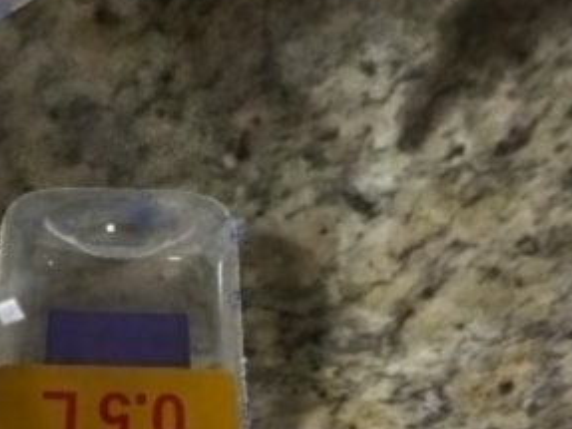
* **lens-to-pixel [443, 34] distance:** 16.5 cm
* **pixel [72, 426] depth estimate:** 8.9 cm
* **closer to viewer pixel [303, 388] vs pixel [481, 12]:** pixel [481, 12]
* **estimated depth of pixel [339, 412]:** 21.4 cm
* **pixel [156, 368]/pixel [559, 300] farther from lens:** pixel [559, 300]
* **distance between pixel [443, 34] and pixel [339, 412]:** 13.9 cm
